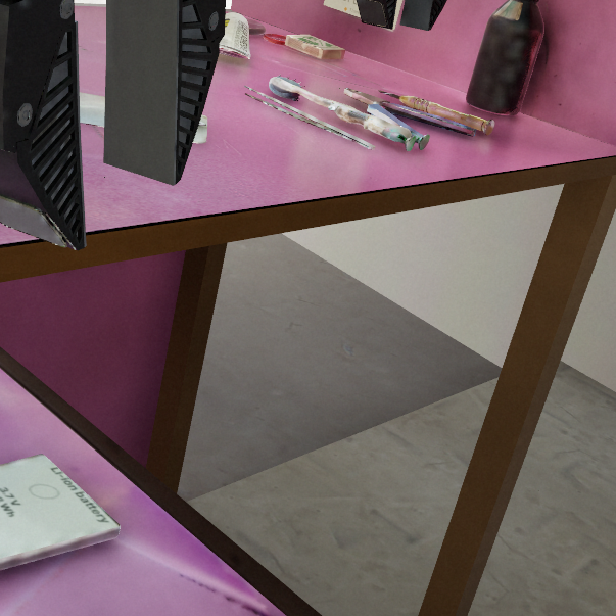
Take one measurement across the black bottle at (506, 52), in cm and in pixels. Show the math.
Physical size ≈ 5.2 cm
Edge pixels: (480, 44), (535, 61)
Size in the image = √((535 − 480)² + (61 − 44)²) = 58 px
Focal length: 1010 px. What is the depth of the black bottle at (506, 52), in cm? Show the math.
Depth = focal length × physical size / size in the image = 1010 × 5.2 / 58 = 90.6 cm
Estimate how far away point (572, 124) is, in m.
0.929
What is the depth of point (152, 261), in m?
1.281
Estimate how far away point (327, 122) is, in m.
0.783
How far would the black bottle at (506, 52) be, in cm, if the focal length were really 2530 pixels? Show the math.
Depth = focal length × physical size / size in the image = 2530 × 5.2 / 58 = 226.8 cm
